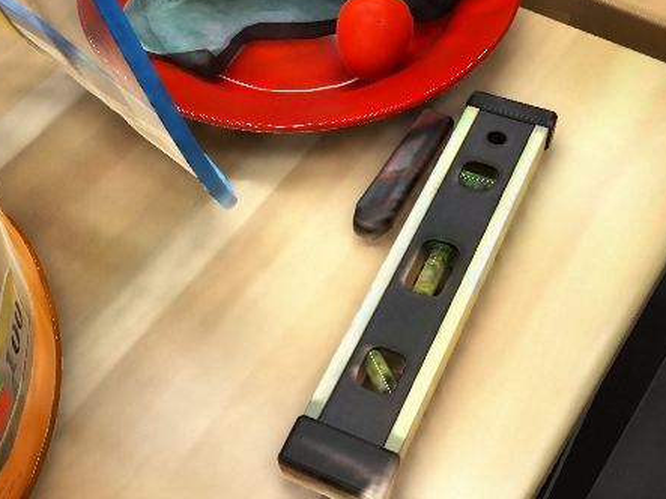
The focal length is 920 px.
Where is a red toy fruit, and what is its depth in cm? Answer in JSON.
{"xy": [370, 21], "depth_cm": 47.4}
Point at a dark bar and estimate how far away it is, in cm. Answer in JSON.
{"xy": [414, 158], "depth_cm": 45.9}
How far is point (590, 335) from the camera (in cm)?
40.7
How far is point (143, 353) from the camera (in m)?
0.415
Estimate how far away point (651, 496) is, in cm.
137.0
